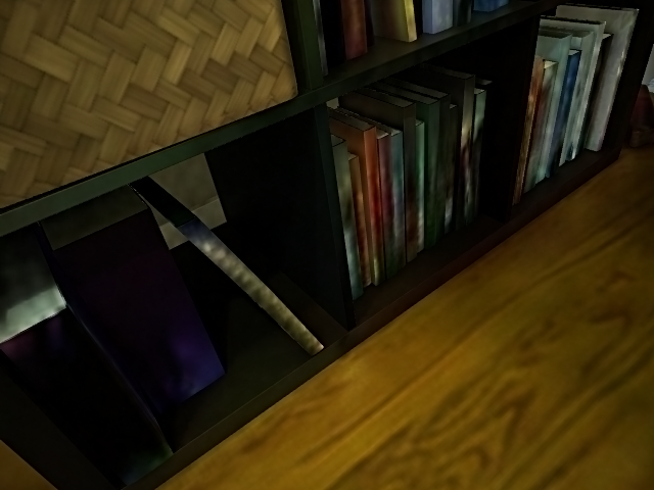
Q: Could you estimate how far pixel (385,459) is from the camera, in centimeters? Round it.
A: 54
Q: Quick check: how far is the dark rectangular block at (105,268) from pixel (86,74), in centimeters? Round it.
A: 20
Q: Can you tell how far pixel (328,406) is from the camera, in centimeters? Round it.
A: 61
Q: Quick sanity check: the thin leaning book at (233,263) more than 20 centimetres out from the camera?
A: Yes.
